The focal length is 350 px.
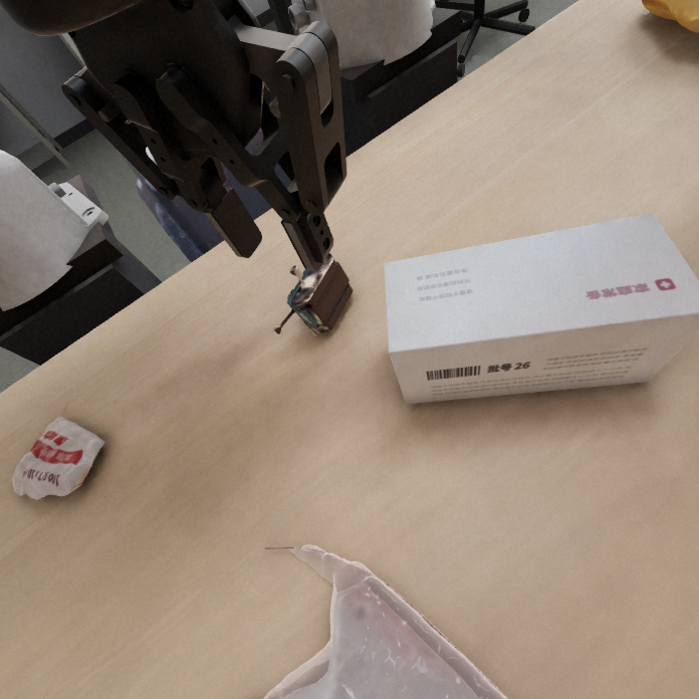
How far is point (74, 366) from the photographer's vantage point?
1.039ft

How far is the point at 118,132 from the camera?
0.178 m

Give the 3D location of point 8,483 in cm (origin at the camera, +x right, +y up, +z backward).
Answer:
(-25.6, -10.2, -26.5)

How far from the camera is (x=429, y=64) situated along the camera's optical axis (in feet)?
1.485

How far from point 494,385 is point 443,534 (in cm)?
8.2

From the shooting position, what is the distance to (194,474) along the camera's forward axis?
225 mm

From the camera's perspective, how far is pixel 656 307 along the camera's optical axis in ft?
0.453

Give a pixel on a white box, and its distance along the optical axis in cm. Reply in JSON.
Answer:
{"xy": [573, 301], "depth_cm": 15.0}

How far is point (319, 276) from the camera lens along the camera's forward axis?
237 mm

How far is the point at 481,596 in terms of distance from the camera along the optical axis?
15.2 cm

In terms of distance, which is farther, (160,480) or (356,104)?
(356,104)

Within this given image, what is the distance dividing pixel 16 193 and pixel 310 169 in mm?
367

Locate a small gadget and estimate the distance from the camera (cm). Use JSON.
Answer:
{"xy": [326, 289], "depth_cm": 24.4}

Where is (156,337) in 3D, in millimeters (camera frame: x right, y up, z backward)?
(-167, 9, -307)

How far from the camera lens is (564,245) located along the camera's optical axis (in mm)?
167

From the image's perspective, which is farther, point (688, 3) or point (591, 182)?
point (688, 3)

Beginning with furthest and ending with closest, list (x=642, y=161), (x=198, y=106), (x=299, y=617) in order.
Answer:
(x=642, y=161)
(x=299, y=617)
(x=198, y=106)

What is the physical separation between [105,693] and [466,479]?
0.701ft

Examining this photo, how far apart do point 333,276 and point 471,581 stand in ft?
0.643
